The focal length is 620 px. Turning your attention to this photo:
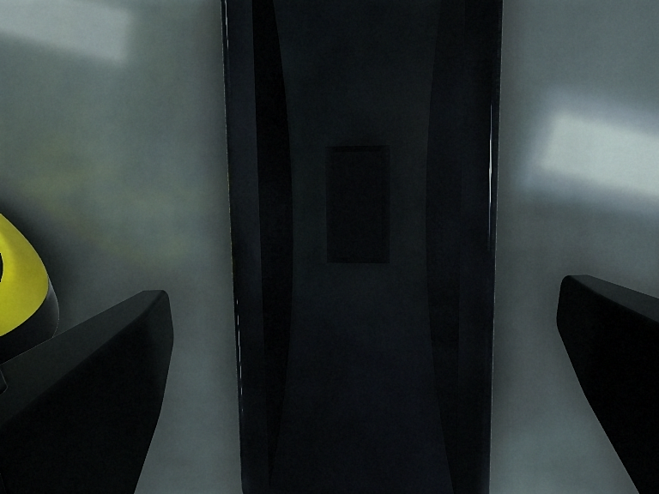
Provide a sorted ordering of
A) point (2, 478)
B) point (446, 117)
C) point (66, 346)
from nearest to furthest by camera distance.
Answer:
1. point (2, 478)
2. point (66, 346)
3. point (446, 117)

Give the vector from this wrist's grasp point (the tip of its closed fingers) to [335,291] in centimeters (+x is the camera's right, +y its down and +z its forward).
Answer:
(-0.6, -0.3, 0.2)

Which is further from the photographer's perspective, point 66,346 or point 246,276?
point 246,276

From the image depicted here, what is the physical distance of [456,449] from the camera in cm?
11.2

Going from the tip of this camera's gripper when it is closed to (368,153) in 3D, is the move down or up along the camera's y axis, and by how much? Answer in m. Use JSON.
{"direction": "up", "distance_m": 0.028}

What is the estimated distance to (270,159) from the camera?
0.110 metres

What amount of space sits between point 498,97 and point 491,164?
11mm

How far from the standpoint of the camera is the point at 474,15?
100mm

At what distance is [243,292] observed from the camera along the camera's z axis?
11.5cm

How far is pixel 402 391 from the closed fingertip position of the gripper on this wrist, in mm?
17

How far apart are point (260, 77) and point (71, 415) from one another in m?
0.064

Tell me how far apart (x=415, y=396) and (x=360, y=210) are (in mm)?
36

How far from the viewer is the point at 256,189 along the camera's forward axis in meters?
0.111

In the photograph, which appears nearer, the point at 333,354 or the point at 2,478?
the point at 2,478

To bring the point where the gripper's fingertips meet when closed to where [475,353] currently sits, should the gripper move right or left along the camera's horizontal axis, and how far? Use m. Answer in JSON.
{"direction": "right", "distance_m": 0.019}

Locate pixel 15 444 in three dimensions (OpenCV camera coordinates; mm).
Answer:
(-31, 20, 61)

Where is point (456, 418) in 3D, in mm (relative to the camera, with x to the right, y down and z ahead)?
(23, 31, 112)

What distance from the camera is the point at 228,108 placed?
4.32 inches

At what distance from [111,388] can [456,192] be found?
6.2 centimetres

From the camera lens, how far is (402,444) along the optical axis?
0.115 m

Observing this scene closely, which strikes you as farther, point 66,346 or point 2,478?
point 66,346

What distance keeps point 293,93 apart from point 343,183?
0.018m

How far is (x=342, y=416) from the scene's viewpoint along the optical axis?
0.116 meters

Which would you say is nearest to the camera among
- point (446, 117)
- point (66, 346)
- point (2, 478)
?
point (2, 478)

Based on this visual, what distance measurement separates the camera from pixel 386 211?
0.109m

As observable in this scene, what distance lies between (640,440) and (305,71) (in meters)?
0.078

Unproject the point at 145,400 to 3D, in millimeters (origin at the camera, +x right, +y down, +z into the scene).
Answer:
(-28, 23, 93)
